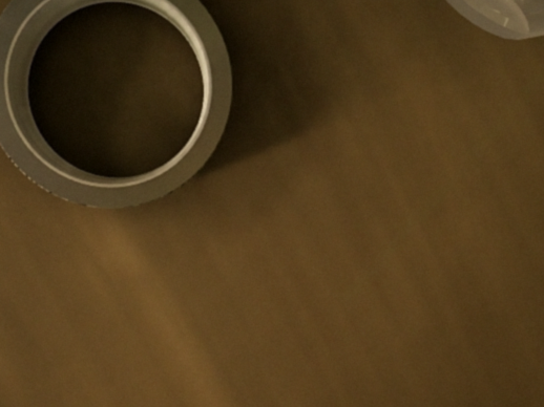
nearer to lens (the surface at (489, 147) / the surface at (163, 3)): surface at (163, 3)
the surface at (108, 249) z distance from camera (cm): 33.1
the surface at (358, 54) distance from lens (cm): 33.8
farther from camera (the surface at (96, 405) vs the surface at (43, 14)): surface at (96, 405)
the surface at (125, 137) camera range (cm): 32.8
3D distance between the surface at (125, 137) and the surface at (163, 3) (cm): 6.5
